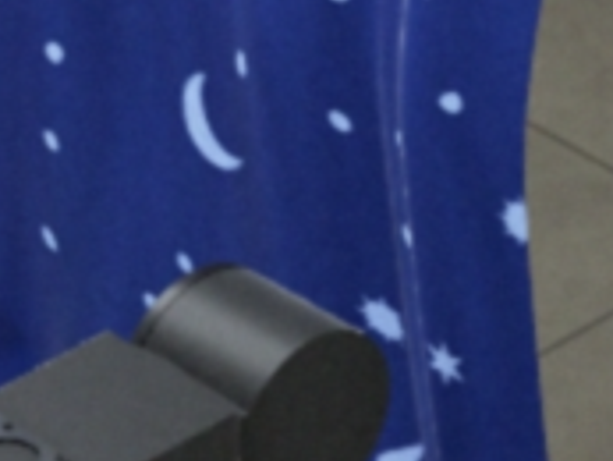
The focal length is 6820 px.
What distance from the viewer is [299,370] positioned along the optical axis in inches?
151.24

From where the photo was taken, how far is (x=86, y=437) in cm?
376.4

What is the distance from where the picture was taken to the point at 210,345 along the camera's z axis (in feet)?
12.645

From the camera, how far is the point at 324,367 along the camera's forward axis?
3.856 metres

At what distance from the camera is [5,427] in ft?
12.351

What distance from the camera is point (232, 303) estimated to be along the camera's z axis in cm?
387.1

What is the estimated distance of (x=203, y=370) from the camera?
385.0cm

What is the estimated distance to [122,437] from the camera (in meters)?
3.764

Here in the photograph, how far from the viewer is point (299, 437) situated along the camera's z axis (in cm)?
386.5
